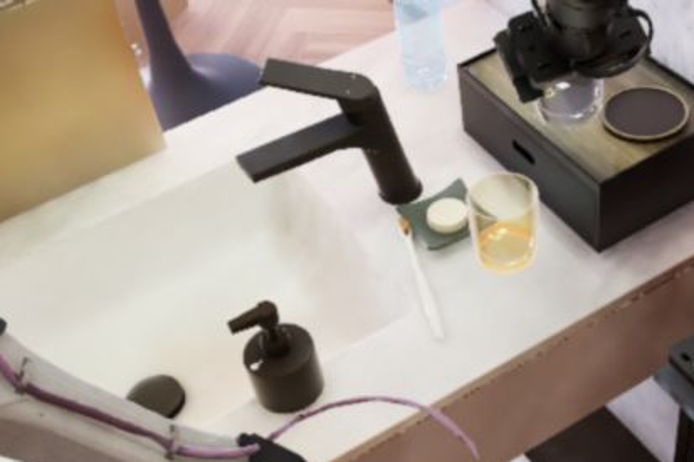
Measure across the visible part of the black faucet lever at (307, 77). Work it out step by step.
Real size ≈ 12.1 cm
Edge pixels: (263, 64), (376, 99)
Apparent size = √((376 − 263)² + (99 − 64)²) = 118 px
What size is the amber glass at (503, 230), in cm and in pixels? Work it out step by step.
Real size ≈ 10.1 cm
Edge pixels: (503, 173), (503, 271)
Apparent size = 271 − 173 = 98 px
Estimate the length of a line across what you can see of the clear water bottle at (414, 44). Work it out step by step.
Real size ≈ 5.7 cm
Edge pixels: (398, 46), (445, 41)
Apparent size = √((445 − 398)² + (46 − 41)²) = 47 px
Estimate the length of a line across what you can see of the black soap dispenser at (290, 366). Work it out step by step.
Real size ≈ 6.6 cm
Edge pixels: (250, 380), (318, 357)
Apparent size = √((318 − 250)² + (380 − 357)²) = 72 px
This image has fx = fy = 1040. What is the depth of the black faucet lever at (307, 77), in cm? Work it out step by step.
Depth = focal length × real size / apparent size = 1040 × 12.1 / 118 = 106.6 cm
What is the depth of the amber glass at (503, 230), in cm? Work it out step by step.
Depth = focal length × real size / apparent size = 1040 × 10.1 / 98 = 107.2 cm
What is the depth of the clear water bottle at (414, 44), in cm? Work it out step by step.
Depth = focal length × real size / apparent size = 1040 × 5.7 / 47 = 126.1 cm
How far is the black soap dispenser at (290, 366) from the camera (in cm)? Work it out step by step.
Depth = focal length × real size / apparent size = 1040 × 6.6 / 72 = 95.3 cm
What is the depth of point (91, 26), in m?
1.146
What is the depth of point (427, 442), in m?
1.016
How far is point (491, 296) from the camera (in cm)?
106.2
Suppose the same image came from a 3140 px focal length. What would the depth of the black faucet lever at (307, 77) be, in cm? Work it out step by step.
Depth = focal length × real size / apparent size = 3140 × 12.1 / 118 = 322.0 cm
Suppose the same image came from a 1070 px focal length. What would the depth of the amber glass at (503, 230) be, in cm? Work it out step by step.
Depth = focal length × real size / apparent size = 1070 × 10.1 / 98 = 110.3 cm
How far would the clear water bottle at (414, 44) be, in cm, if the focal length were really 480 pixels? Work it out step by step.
Depth = focal length × real size / apparent size = 480 × 5.7 / 47 = 58.2 cm
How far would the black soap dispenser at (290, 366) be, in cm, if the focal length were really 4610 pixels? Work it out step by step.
Depth = focal length × real size / apparent size = 4610 × 6.6 / 72 = 422.6 cm
